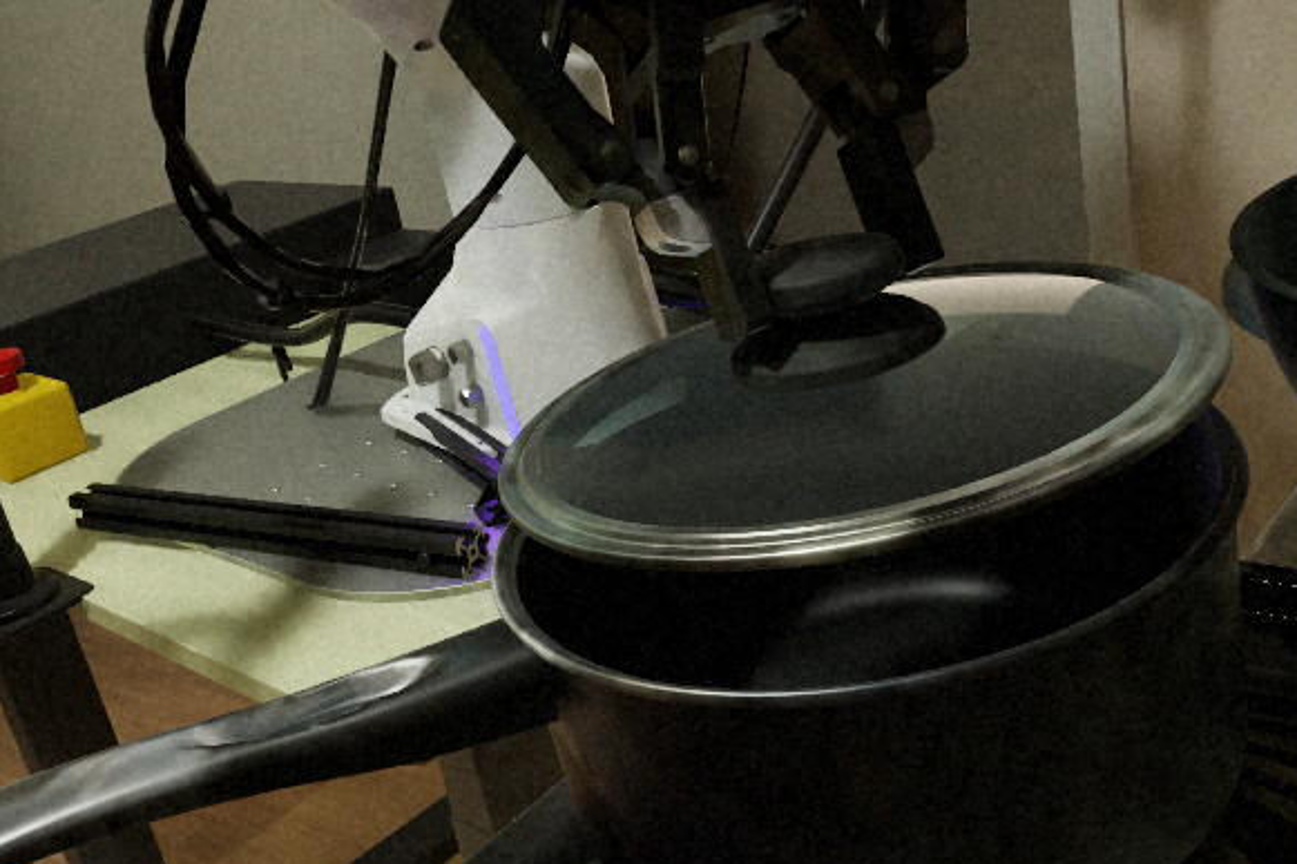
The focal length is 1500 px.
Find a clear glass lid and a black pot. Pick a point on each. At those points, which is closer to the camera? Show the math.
Clear glass lid: pixel (675, 423), depth ≈ 37.5 cm
Black pot: pixel (1036, 771), depth ≈ 32.2 cm
Compare the depths: 32.2 < 37.5
Closer to the camera: black pot
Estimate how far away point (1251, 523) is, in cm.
145.7
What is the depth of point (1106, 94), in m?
1.35
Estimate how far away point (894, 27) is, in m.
0.40
